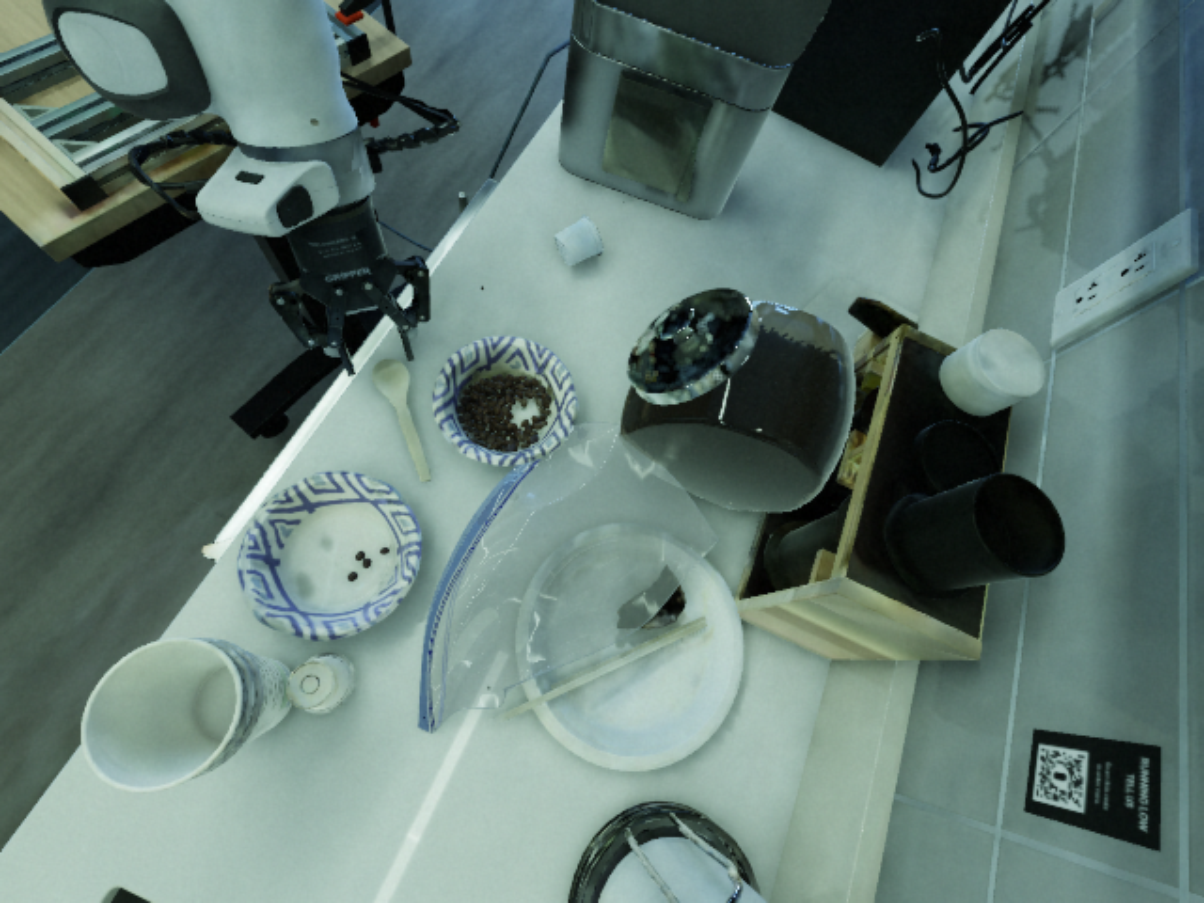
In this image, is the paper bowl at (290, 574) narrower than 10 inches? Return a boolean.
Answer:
True
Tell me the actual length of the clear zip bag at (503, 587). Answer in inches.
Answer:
About 12.6 inches.
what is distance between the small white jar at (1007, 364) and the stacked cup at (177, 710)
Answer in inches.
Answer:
About 27.8 inches.
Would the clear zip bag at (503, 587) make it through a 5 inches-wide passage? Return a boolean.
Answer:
False
